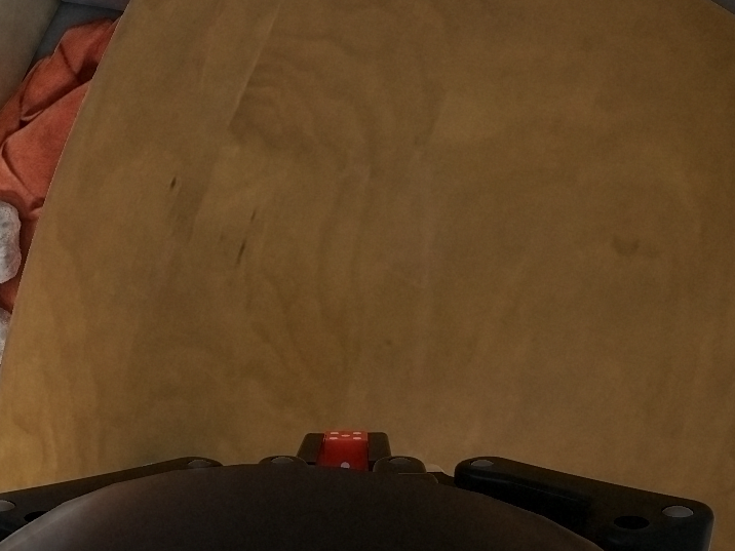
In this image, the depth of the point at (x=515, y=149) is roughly 10.3 inches.
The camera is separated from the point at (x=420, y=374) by 10.0 inches.
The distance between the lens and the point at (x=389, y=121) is 10.3 inches.
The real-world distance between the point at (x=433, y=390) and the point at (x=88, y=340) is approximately 7.0 inches.
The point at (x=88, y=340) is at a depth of 9.8 inches.
